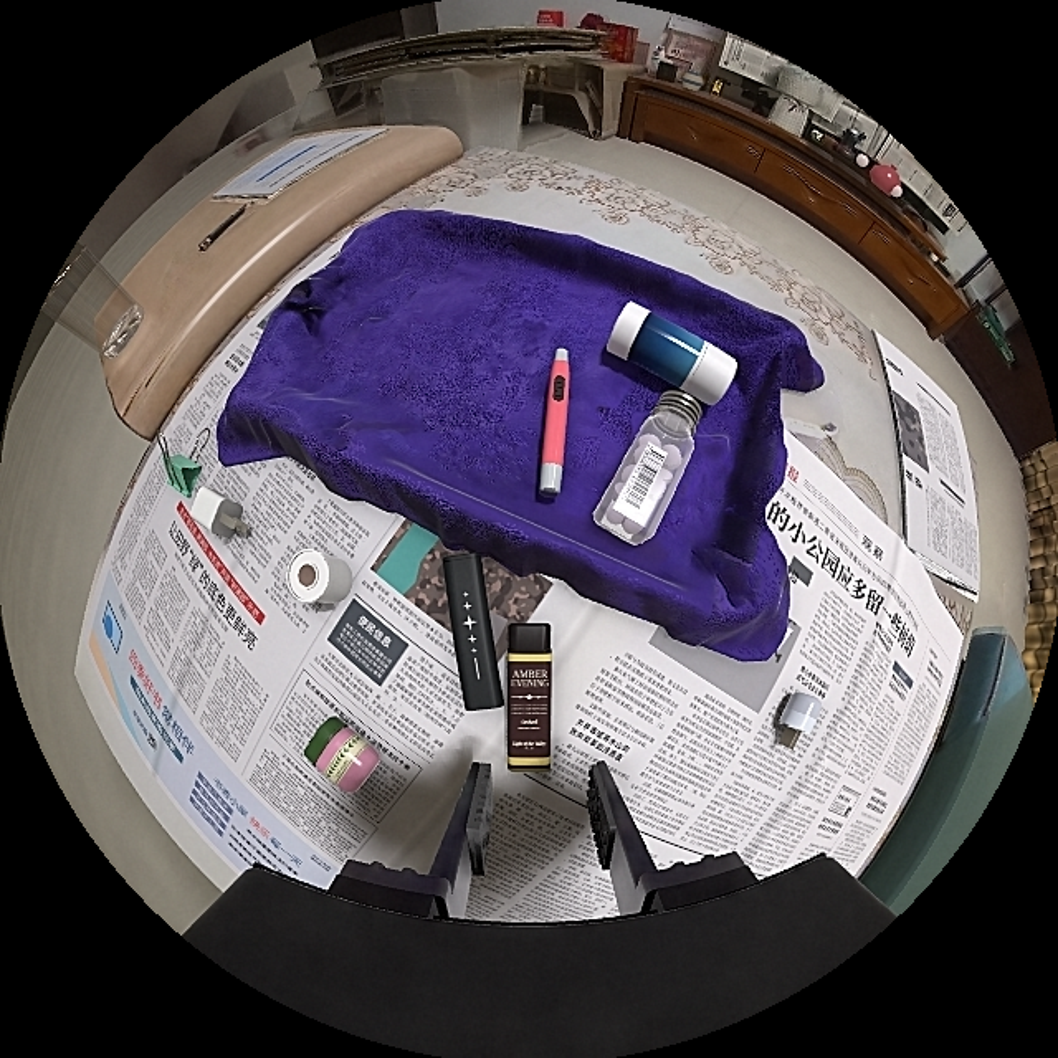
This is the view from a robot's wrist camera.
<question>Let me know the depth of the folded newspaper at pixel (931, 422).</question>
<answer>225 mm</answer>
<question>What depth would a depth sensor at the camera report for the black rectangular case at pixel (481, 652)?</question>
<answer>178 mm</answer>
<question>Work out how far the white cylinder at pixel (319, 569) is from the pink jar at pixel (341, 757).</question>
<answer>103 mm</answer>
<question>Next, the distance between the black rectangular case at pixel (481, 652) and the clear candy bottle at pixel (653, 473).</question>
<answer>122 mm</answer>
<question>What width must the gripper clear to close on the black rectangular case at pixel (481, 652)?</question>
<answer>20 mm</answer>
<question>depth from camera for the clear candy bottle at pixel (653, 473)</question>
<answer>170 mm</answer>
